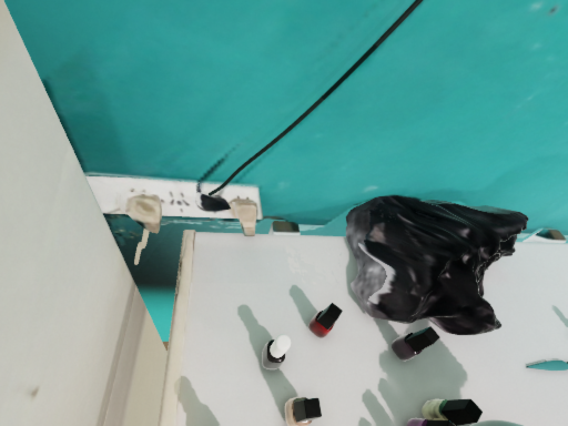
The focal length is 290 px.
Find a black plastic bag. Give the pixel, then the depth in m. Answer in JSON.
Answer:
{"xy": [385, 237], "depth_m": 0.486}

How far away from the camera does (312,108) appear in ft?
1.091

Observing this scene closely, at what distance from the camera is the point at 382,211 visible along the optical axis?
0.508 m

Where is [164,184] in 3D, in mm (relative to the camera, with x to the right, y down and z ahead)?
(-182, -43, 447)

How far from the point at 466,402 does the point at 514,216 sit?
0.973ft

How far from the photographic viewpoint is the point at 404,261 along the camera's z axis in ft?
1.459

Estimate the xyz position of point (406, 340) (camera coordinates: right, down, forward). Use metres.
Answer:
(0.168, 0.174, 0.400)

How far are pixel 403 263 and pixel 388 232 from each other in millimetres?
64

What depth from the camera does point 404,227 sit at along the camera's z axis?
48.2cm

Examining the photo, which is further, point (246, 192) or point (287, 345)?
point (246, 192)

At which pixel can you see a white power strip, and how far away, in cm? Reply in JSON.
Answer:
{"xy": [249, 211], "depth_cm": 46.4}

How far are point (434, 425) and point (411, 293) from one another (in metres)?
0.151

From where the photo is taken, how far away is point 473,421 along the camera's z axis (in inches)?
12.70

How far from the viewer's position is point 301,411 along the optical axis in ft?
1.001

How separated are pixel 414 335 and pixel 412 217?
0.635ft

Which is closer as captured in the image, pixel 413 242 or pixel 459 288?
pixel 459 288

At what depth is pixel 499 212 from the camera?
48.4cm

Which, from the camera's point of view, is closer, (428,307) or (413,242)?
(428,307)

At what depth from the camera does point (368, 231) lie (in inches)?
19.65
